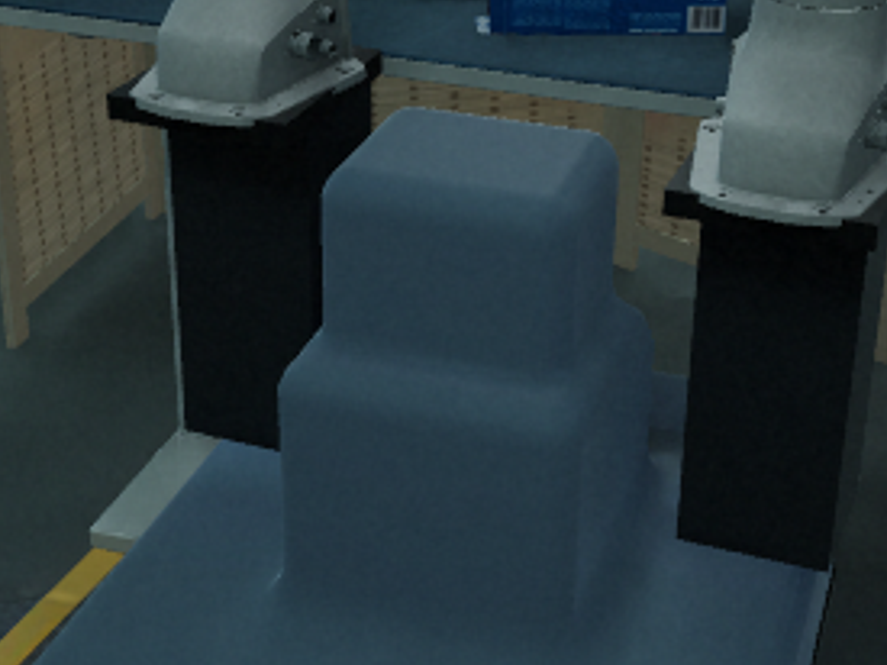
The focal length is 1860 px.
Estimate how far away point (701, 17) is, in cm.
186.1
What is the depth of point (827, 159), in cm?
143.5
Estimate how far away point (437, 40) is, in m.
1.827
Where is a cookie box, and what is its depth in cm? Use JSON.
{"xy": [517, 4], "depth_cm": 183.4}
